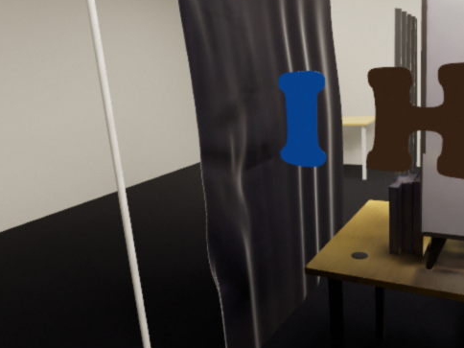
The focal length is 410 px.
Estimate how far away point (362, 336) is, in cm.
223.1
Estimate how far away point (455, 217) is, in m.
1.28
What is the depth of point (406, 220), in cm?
147.3
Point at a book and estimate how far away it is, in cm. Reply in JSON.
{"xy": [395, 197], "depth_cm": 144.0}
